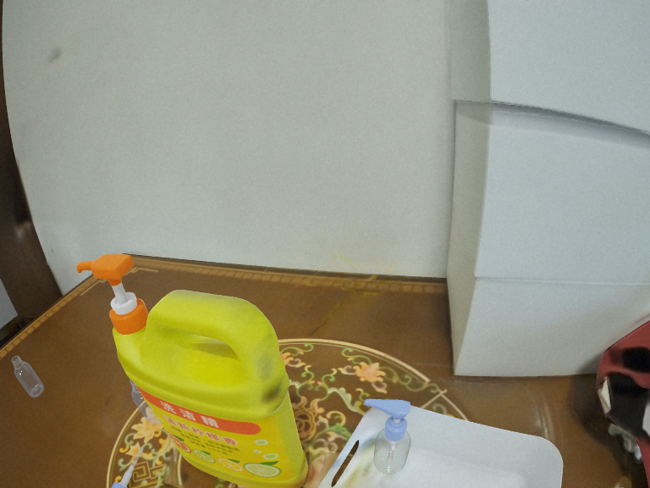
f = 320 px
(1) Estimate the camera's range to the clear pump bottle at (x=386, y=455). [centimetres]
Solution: 25.7
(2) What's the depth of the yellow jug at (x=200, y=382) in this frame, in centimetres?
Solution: 19.4
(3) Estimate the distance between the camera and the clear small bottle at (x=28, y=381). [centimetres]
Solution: 32.6
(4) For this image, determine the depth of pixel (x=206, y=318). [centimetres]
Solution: 17.7
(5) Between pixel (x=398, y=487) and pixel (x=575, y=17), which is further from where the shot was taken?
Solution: pixel (x=398, y=487)
